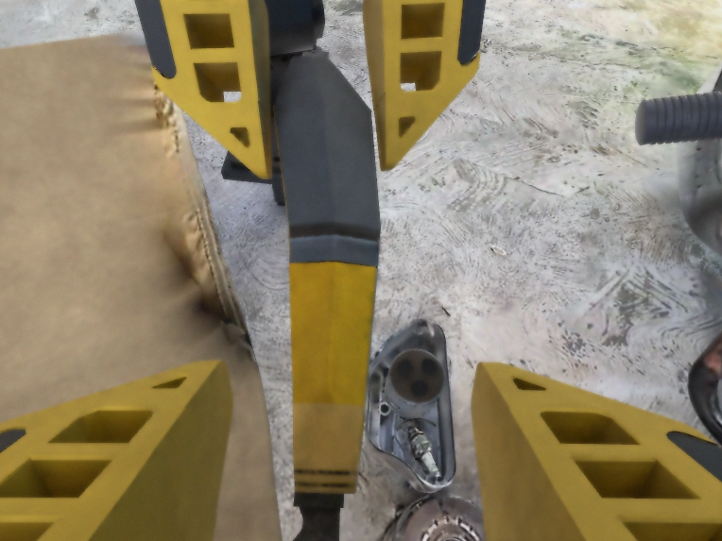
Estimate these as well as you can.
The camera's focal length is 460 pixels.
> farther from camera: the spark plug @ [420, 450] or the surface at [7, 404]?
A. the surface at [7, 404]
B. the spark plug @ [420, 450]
B. the spark plug @ [420, 450]
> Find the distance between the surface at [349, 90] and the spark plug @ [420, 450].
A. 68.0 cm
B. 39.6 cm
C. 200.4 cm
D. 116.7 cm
B. 39.6 cm
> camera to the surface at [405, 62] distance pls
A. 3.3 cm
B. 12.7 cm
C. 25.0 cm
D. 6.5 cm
B. 12.7 cm
